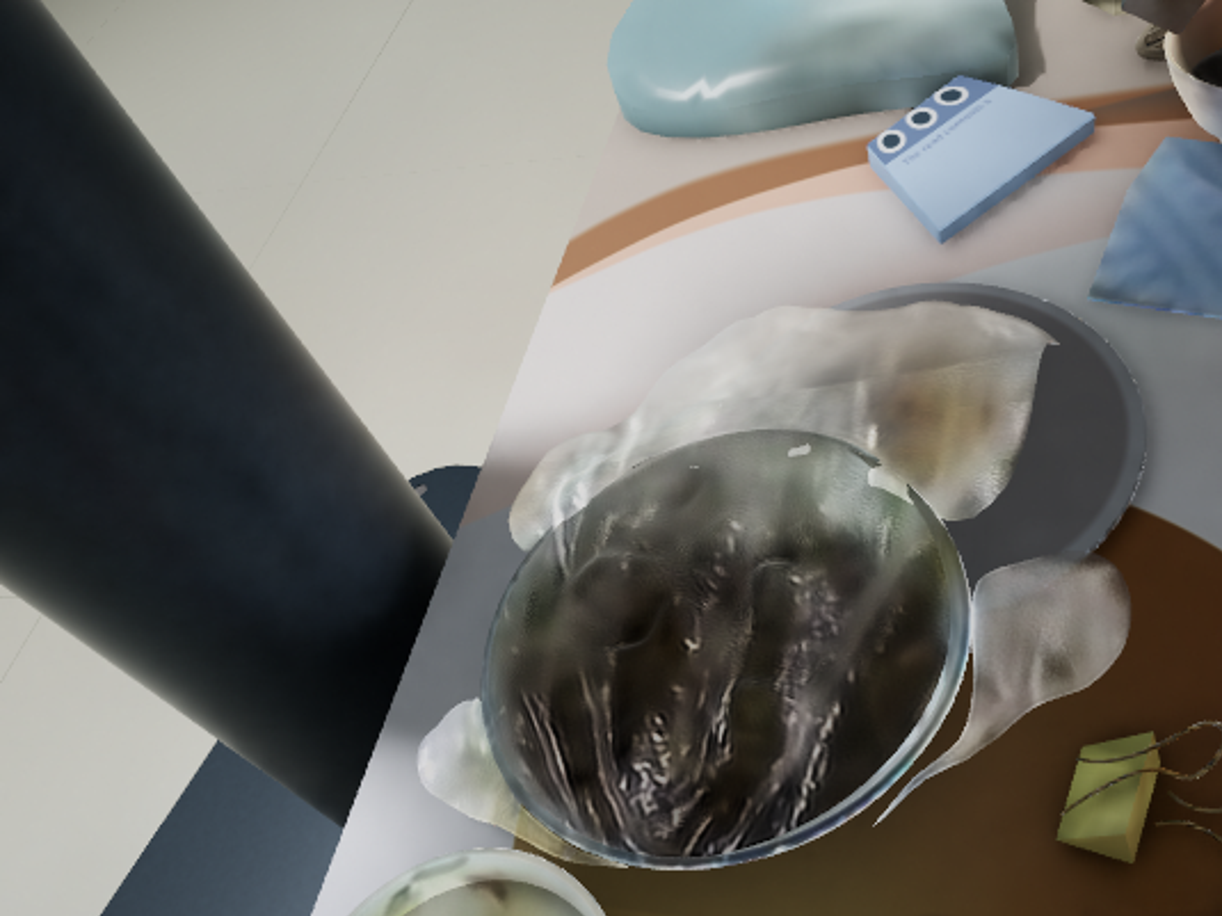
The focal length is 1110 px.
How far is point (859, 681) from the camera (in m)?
0.362
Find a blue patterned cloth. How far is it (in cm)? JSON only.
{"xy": [1211, 222], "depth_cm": 52.3}
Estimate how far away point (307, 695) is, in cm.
50.1
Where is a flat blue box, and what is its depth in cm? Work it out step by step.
Location: (933, 170)
Endpoints: (898, 198), (1037, 96)
Apparent size = sqrt((1037 - 898)**2 + (198 - 96)**2) = 172 px
True size ~ 9.4 cm
Distance from the camera = focal length * true size / apparent size = 1110 * 9.4 / 172 = 60.7 cm
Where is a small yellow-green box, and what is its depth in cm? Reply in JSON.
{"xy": [1102, 821], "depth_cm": 36.4}
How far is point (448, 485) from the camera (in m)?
0.968
